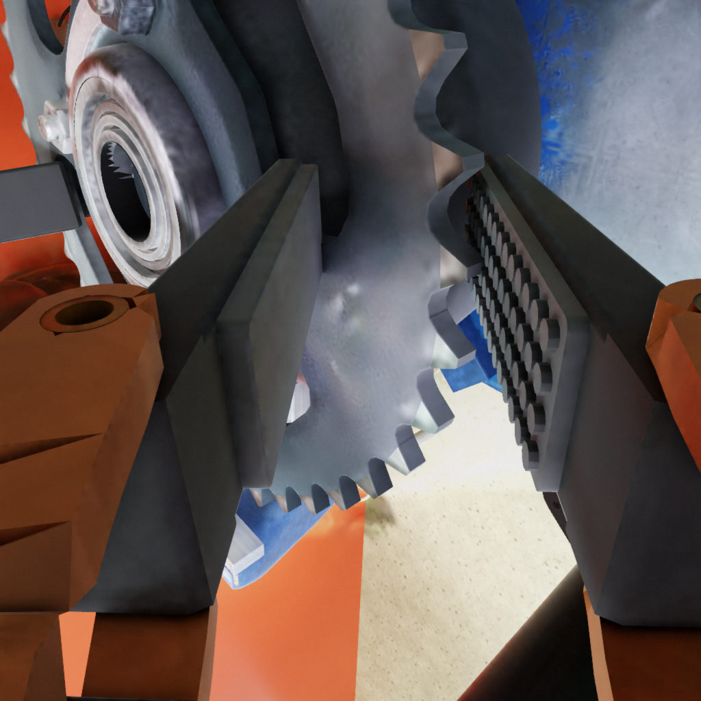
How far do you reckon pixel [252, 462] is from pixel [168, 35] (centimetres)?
10.3

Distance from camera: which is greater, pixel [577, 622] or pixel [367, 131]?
pixel [577, 622]

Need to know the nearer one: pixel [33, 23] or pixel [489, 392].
pixel [33, 23]

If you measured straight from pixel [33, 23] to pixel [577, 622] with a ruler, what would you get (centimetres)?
56.0

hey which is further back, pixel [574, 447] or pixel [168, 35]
pixel [168, 35]

